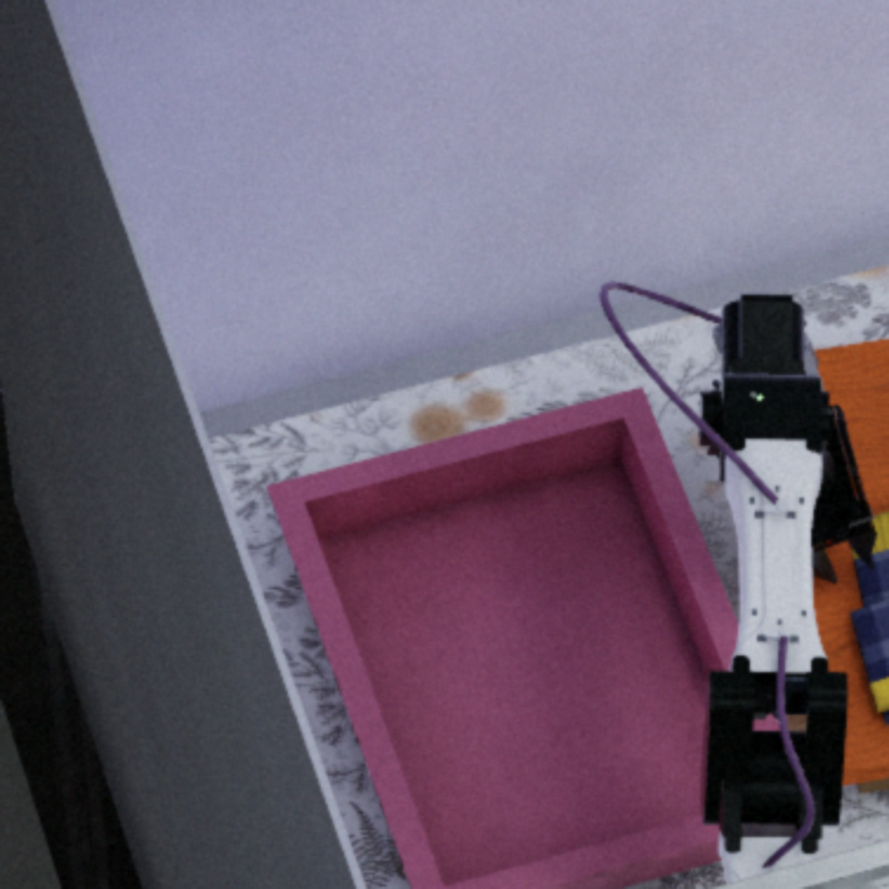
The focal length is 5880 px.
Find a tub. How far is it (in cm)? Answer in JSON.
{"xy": [486, 694], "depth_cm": 424.4}
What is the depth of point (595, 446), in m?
4.331
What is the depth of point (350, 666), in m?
4.186
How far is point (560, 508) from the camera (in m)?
4.332
